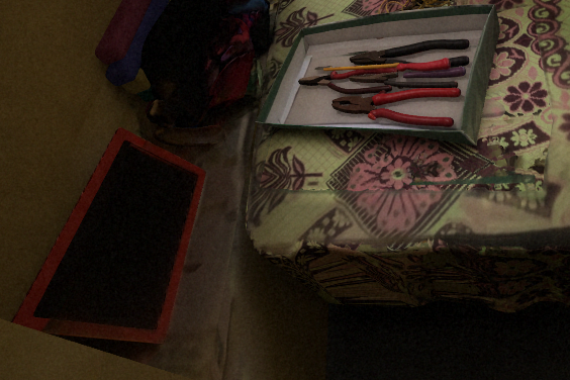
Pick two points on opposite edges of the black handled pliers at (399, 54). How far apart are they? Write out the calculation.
True size ~ 19.1 cm
Edge pixels: (354, 63), (468, 42)
Apparent size = sqrt((468 - 354)**2 + (63 - 42)**2) = 116 px
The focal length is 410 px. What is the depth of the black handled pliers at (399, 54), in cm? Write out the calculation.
Depth = focal length * true size / apparent size = 410 * 19.1 / 116 = 67.5 cm
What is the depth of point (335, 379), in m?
0.92
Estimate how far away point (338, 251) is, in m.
0.62
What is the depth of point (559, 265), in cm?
52.4
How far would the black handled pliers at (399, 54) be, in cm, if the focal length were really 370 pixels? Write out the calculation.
Depth = focal length * true size / apparent size = 370 * 19.1 / 116 = 60.9 cm
